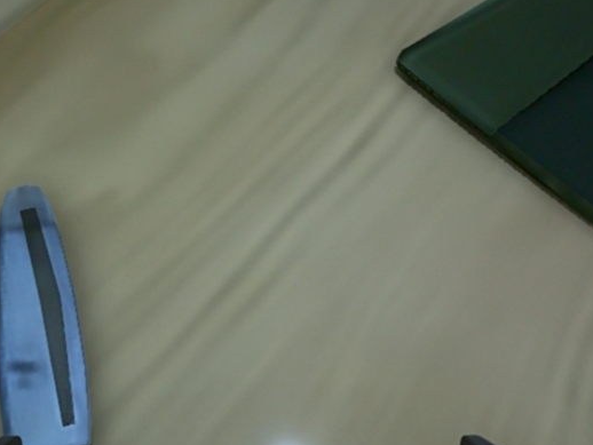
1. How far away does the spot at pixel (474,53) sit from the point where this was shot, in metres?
About 0.222 m.
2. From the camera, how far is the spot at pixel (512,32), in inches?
About 9.0 in.
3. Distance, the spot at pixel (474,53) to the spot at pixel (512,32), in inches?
About 0.6 in.
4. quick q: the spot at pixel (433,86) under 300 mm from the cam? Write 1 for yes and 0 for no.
1
